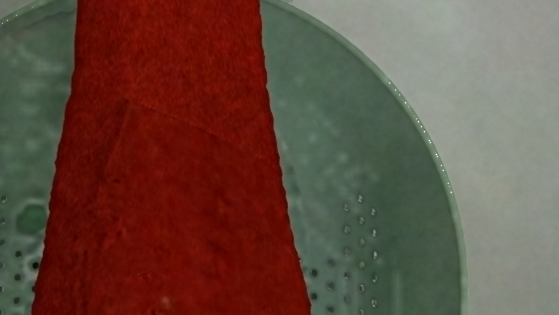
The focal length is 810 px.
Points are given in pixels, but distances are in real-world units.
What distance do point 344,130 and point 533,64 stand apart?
0.098m

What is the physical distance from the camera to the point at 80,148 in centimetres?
15.9

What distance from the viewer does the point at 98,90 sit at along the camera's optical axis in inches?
6.36

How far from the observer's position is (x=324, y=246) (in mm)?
319

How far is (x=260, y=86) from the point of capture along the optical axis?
0.179 metres

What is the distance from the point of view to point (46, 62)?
0.274 metres

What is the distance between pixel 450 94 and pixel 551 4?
0.055m

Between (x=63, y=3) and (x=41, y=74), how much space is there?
0.050 metres

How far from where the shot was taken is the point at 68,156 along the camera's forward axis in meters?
0.162

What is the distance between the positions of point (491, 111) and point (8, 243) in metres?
0.201

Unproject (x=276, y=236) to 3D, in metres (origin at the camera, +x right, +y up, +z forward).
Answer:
(-0.001, -0.016, 0.165)

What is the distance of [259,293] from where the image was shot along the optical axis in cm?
15.4

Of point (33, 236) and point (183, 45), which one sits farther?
point (33, 236)

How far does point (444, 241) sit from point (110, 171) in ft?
0.411

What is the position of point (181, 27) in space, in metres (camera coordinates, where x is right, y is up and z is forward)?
(-0.020, 0.027, 0.166)

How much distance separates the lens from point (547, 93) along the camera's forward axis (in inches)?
13.47

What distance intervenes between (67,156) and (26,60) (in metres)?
0.114

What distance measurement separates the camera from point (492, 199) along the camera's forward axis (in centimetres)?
33.8

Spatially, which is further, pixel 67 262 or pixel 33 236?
pixel 33 236

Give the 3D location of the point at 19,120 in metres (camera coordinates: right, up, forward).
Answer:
(-0.096, 0.014, 0.291)
